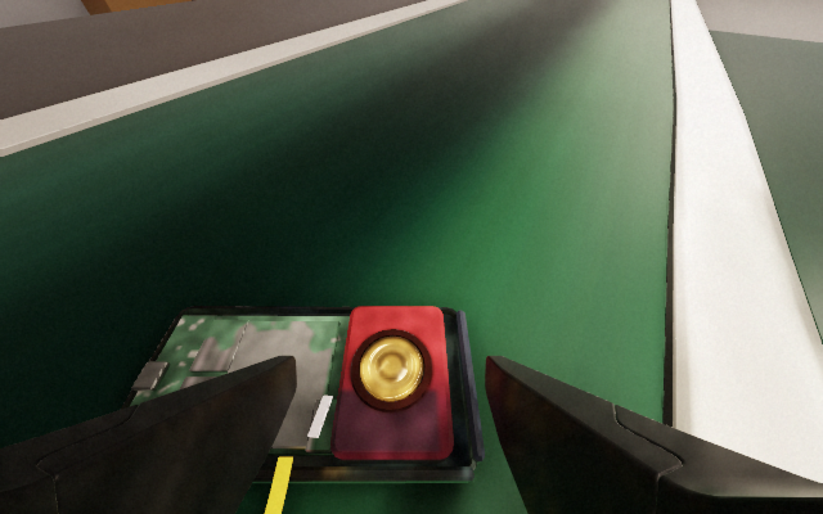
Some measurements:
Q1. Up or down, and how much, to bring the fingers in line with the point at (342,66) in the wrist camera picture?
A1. Up by 9.2 inches

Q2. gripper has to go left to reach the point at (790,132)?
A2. No

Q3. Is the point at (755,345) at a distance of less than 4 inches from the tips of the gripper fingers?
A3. No

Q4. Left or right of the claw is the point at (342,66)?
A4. Left

